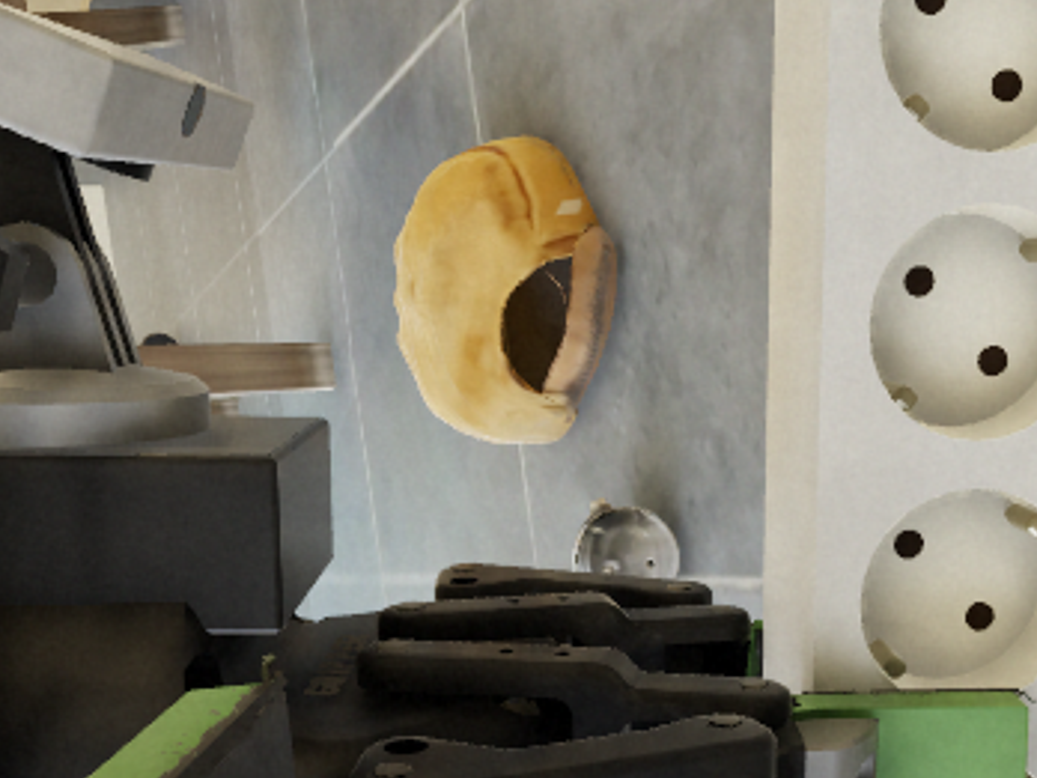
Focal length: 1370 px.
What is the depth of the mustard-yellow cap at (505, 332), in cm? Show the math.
Real size: about 18.7 cm
Edges: (505, 140), (505, 444)
Apparent size = 444 - 140 = 304 px
Depth = focal length * real size / apparent size = 1370 * 18.7 / 304 = 84.3 cm
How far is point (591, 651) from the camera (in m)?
0.22
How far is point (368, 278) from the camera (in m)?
1.23
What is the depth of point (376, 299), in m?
1.22
